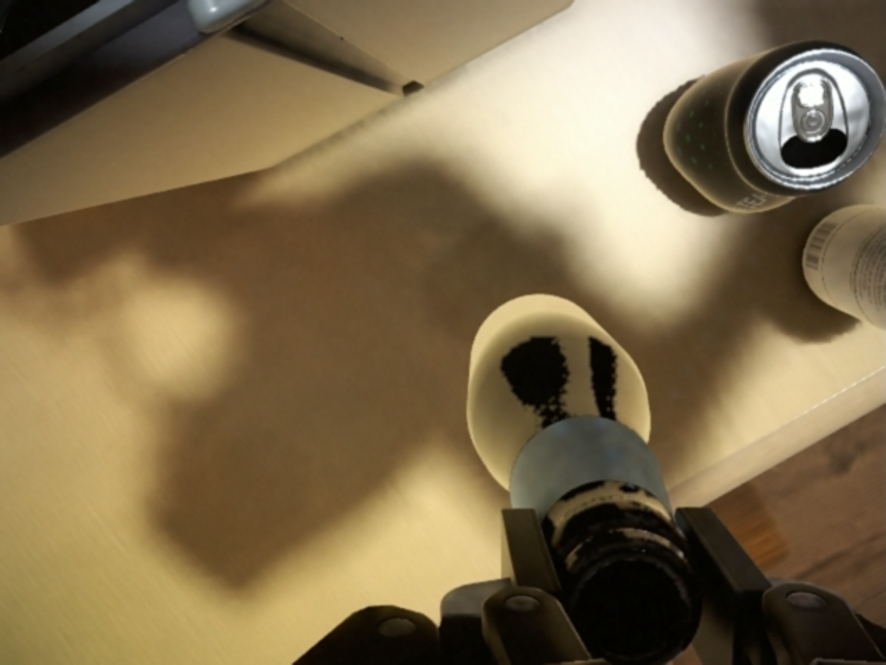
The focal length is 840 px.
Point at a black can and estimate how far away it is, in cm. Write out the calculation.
Position in the image: (805, 129)
Opposite edges: (753, 55), (800, 196)
Size in the image = √((800 − 753)² + (196 − 55)²) = 149 px
Actual size ≈ 6.2 cm
Distance = focal length × actual size / size in the image = 840 × 6.2 / 149 = 35.0 cm
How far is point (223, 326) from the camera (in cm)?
49.2
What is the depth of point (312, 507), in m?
0.51
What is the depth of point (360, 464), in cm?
50.4
